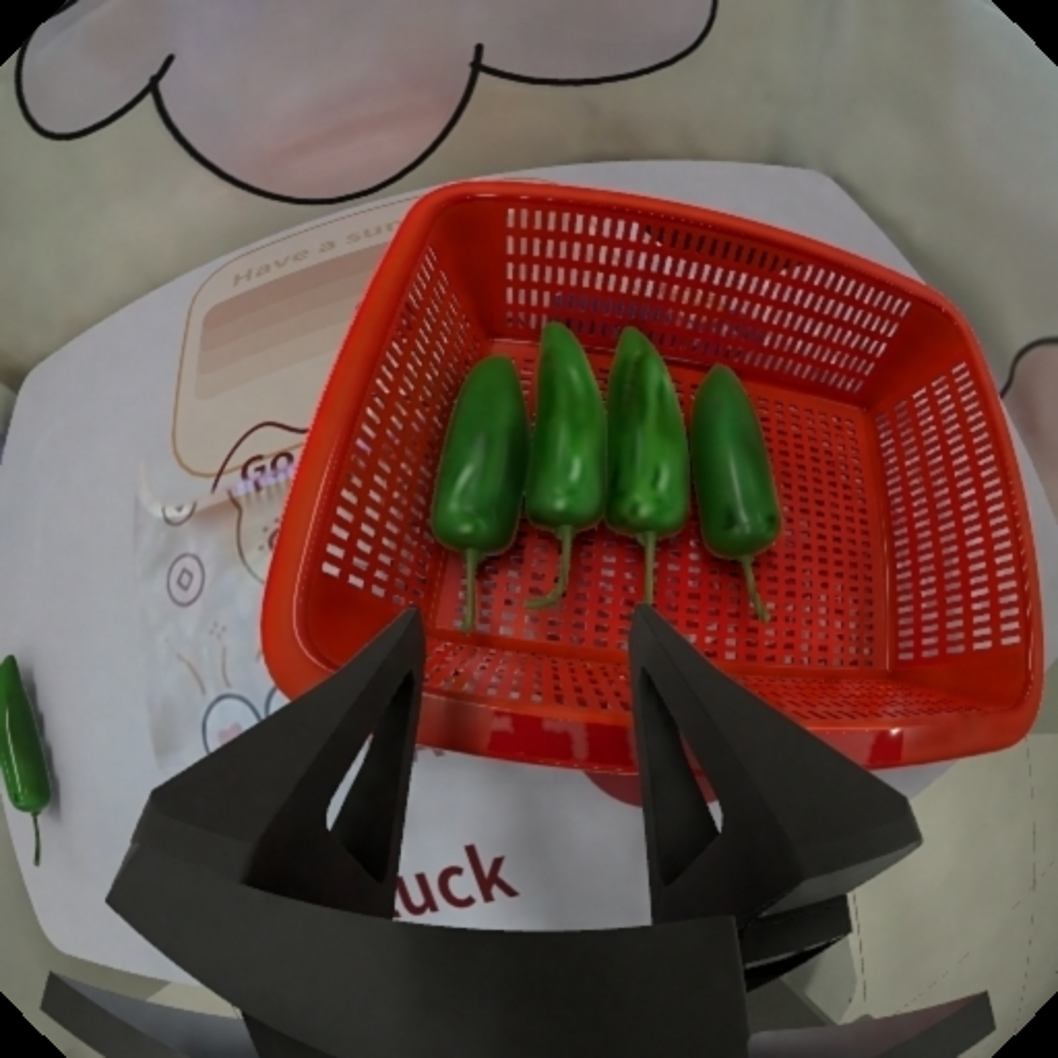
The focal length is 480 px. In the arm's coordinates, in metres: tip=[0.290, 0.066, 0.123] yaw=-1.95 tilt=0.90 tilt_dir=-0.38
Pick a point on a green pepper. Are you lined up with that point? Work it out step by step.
Green pepper: pixel (730, 451)
Where the gripper would land if lowered vertically: (527, 653)
Gap right in the picture ≈ 0.098 m
Gap up in the picture ≈ 0.093 m
Picture right, in the arm's axes = (cos(yaw), sin(yaw)) = (cos(-1.95), sin(-1.95)) = (-0.370, -0.929)
Picture up, in the arm's axes = (-sin(yaw), cos(yaw)) = (0.929, -0.370)
Move = gap right × picture right + gap up × picture up = 0.098 × (-0.370, -0.929) + 0.093 × (0.929, -0.370) = (0.050, -0.125) m
Goal = tip + move = (0.290, 0.066) + (0.050, -0.125) = (0.340, -0.059) m
Length of the move = √(0.050² + (-0.125)²) = 0.135 m
Lined up (within 0.02 m)? 0.135 ≥ 0.02, so no
